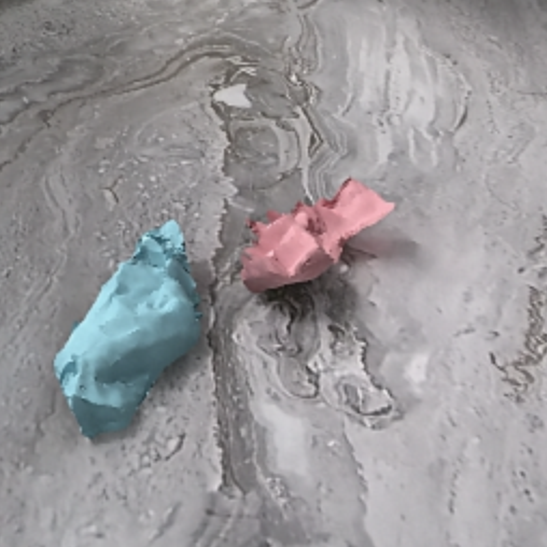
1. please estimate depth for the pink paper scrap at [293, 240]
Give it in cm.
46.9 cm
2. What's the distance from my viewpoint to the light blue paper scrap at [130, 319] in cm?
42.4 cm
3. How far from the camera would you say the point at [52, 29] is in cm?
62.0 cm
4. Which one is more distant from the lens: the point at [453, 225] or the point at [186, 298]?
The point at [453, 225]
